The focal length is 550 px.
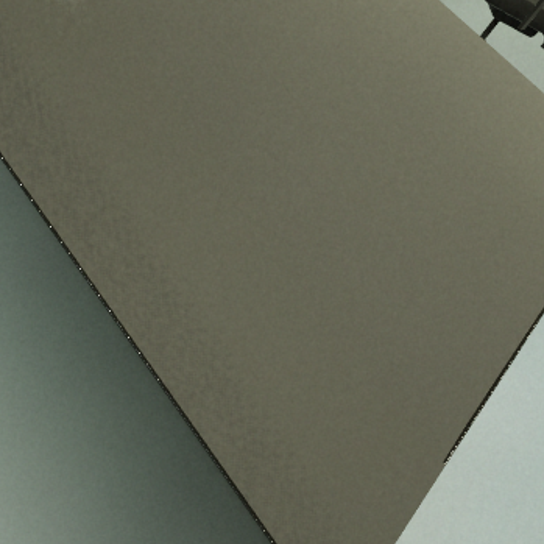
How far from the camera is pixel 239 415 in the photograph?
20.1cm

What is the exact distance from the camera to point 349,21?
0.400 m

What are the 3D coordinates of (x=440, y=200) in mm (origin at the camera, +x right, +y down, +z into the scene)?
(102, -43, 315)

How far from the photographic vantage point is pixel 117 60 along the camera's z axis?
0.892 feet

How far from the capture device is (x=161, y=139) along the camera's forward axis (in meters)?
0.254

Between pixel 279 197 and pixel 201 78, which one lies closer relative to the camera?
pixel 279 197

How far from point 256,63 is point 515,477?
4.092 ft

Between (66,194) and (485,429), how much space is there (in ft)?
4.250

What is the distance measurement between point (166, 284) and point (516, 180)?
26.8cm

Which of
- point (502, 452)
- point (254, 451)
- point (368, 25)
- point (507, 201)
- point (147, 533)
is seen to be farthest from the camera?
point (502, 452)

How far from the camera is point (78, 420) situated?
26.3 centimetres

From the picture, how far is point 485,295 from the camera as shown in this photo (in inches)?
11.17

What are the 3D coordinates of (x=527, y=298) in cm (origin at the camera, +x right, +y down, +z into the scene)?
(14.3, 1.5, 29.6)

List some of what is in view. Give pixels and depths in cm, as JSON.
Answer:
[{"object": "large box", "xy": [113, 195], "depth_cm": 22.8}]

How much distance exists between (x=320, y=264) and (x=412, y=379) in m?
0.063

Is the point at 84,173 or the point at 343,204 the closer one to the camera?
the point at 84,173

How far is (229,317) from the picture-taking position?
219 mm

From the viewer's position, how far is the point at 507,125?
16.07 inches
